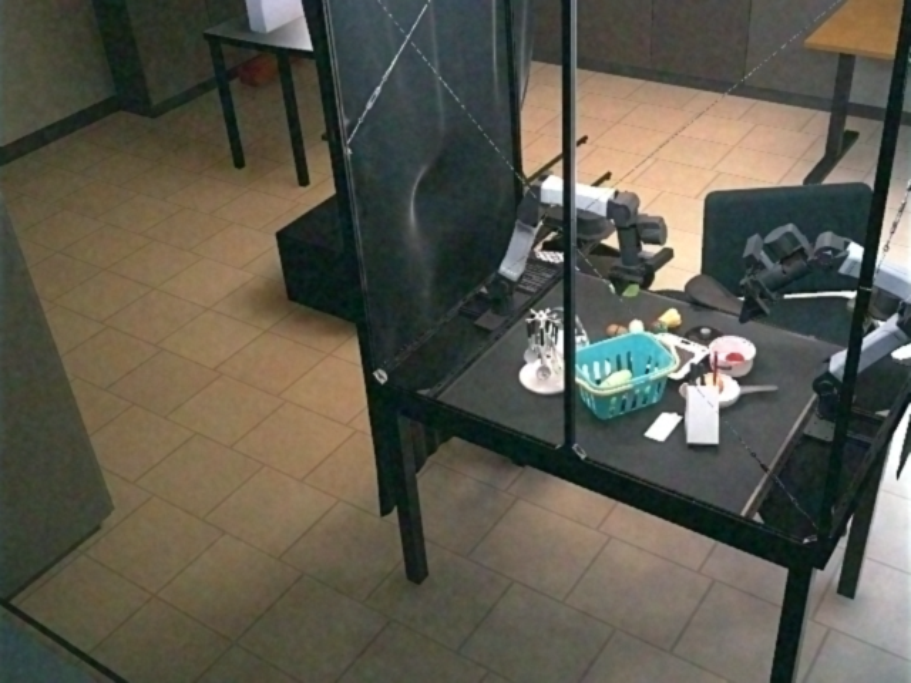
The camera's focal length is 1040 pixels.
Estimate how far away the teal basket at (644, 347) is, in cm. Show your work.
Real size ≈ 25.3 cm
Edges: (579, 388), (677, 355)
Apparent size = √((677 - 579)² + (388 - 355)²) = 103 px
Distance = focal length · real size / apparent size = 1040 · 25.3 / 103 = 255.5 cm
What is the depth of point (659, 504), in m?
2.365
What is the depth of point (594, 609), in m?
3.066
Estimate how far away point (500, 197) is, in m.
3.073
